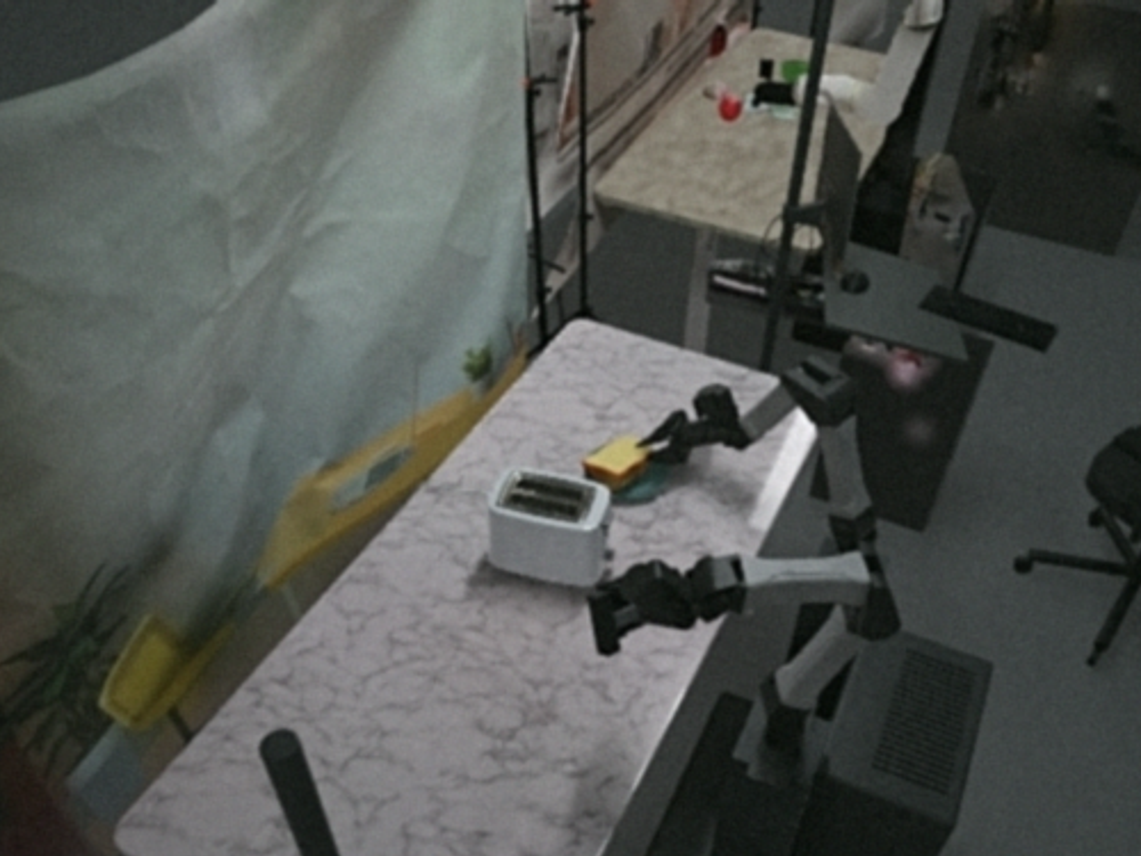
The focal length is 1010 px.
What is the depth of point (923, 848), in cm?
184.3
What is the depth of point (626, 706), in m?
1.780
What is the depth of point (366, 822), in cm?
159.7
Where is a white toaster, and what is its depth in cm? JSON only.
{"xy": [528, 523], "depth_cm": 185.2}
